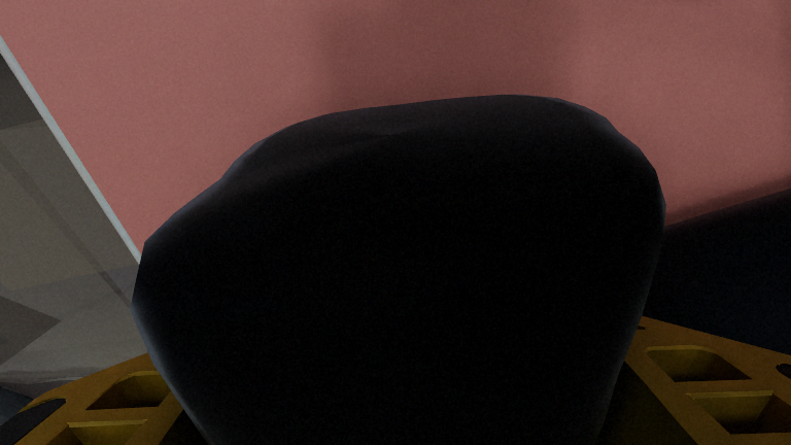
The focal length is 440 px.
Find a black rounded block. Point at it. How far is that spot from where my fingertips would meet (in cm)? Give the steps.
Where the fingertips would meet: pixel (411, 324), depth ≈ 9.6 cm
Black rounded block: pixel (356, 298), depth ≈ 3.9 cm
Forward = object depth − fingertip depth = 3.9 − 9.6 = -5.7 cm
Right of the fingertips ≈ -0.7 cm
Down from the fingertips ≈ -1.6 cm
Total distance = √(forward² + right² + down²) = √((-5.7)² + (-0.7)² + (-1.6)²) = 6.0 cm
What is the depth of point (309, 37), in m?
0.11
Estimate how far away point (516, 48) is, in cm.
10.9
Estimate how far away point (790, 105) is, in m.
0.12
